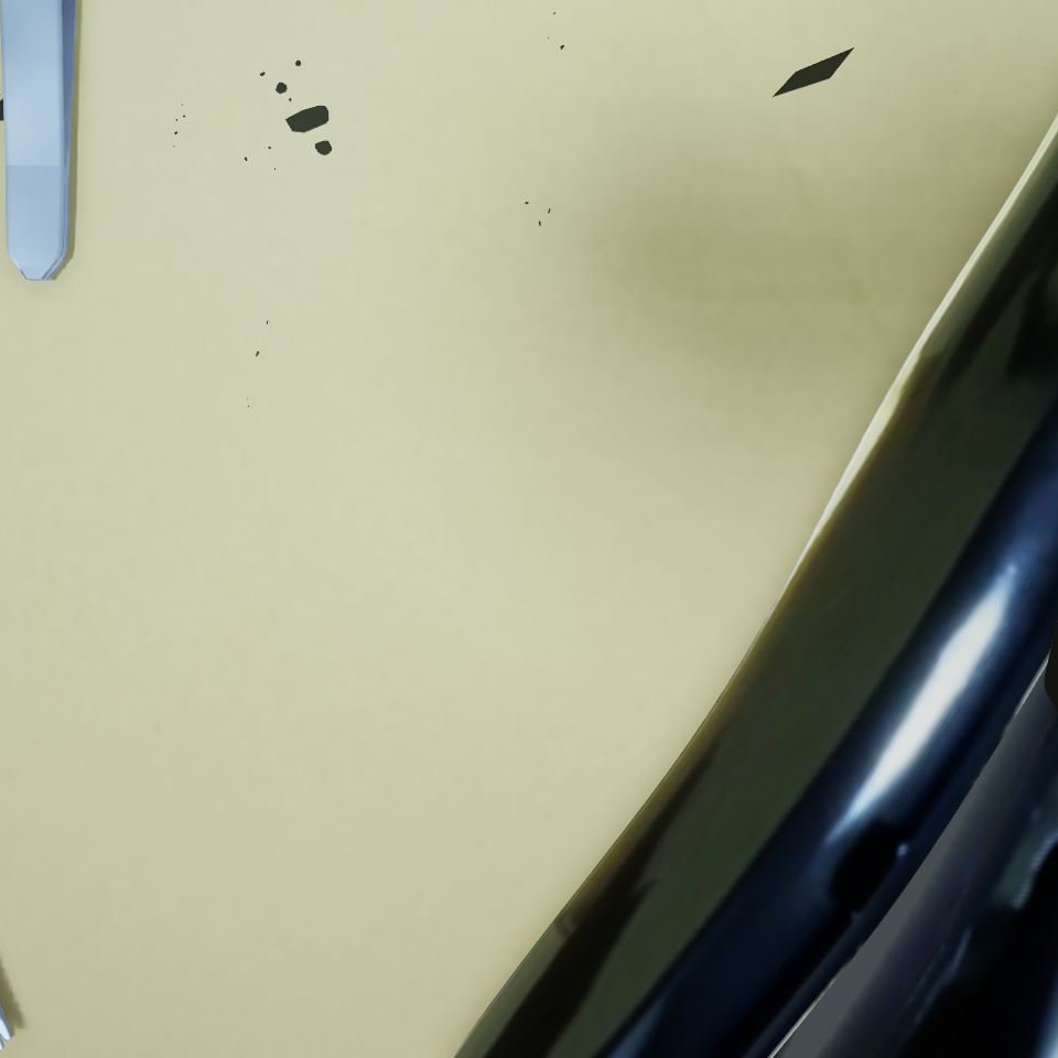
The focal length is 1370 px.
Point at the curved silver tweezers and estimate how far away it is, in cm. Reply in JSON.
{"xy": [41, 52], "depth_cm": 24.3}
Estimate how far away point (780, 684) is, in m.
0.242
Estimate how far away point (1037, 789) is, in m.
0.222
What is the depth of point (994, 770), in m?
0.235
